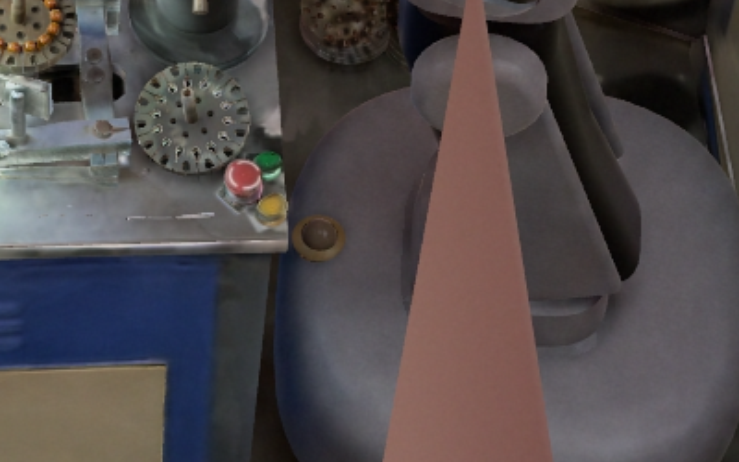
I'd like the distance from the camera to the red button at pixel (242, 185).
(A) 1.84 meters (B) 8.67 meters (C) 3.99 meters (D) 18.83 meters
C
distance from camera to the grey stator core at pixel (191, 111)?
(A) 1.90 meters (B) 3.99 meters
B
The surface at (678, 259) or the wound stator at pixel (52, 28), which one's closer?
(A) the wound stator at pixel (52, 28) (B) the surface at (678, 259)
A
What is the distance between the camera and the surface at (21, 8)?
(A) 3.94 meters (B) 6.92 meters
A
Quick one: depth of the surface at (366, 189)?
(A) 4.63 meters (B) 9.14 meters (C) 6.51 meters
A
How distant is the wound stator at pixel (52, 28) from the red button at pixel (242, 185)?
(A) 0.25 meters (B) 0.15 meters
A
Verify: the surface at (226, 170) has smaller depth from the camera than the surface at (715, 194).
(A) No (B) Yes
B
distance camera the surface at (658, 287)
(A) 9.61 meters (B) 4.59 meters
B
